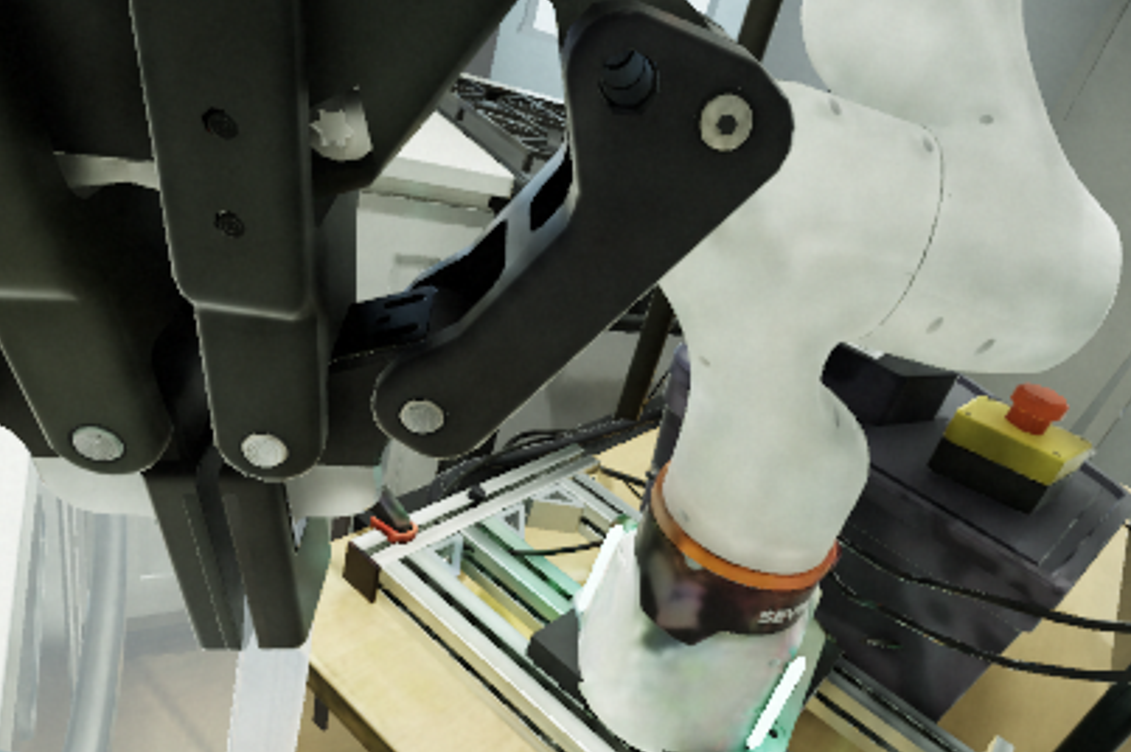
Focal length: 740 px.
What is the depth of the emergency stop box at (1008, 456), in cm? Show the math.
Actual size ~ 9.6 cm
Edges: (989, 496), (1043, 387)
Size in pixels = sqrt((1043 - 989)**2 + (496 - 387)**2) = 122 px
Distance from the camera = focal length * actual size / size in pixels = 740 * 9.6 / 122 = 58.2 cm
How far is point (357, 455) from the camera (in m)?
0.10
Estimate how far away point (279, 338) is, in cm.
7.9
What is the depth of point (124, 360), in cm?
7.9
